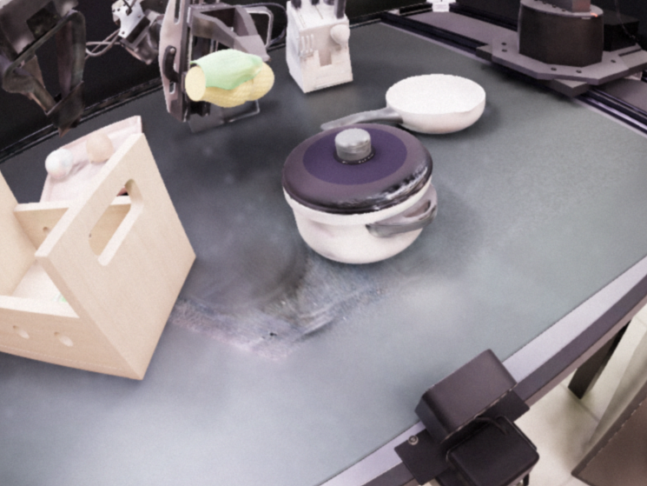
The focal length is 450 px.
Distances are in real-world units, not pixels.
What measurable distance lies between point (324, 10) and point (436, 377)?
0.487 m

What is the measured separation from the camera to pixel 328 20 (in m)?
0.539

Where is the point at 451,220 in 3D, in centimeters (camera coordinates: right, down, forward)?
(11.0, -1.9, 37.5)

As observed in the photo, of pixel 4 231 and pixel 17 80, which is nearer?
pixel 17 80

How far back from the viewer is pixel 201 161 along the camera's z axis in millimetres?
520

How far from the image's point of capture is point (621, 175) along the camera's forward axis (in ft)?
1.260

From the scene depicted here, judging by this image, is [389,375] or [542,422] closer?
[389,375]

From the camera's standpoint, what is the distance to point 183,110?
1.335ft

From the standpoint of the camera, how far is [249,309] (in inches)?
13.27

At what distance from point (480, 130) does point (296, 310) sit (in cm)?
30.5

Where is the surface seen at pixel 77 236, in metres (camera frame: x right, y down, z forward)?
(-0.147, -0.003, 0.242)

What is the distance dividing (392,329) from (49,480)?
27.1 cm

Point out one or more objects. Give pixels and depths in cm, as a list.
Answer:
- white pot (397,232): 31.3 cm
- toy corn (240,68): 29.3 cm
- white pan (411,101): 54.5 cm
- cookware (355,159): 33.1 cm

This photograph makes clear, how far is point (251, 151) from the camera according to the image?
516 millimetres

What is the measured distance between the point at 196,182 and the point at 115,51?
1.337ft

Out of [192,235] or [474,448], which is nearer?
[474,448]

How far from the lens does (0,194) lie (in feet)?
1.186

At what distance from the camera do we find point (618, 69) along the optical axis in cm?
49.7
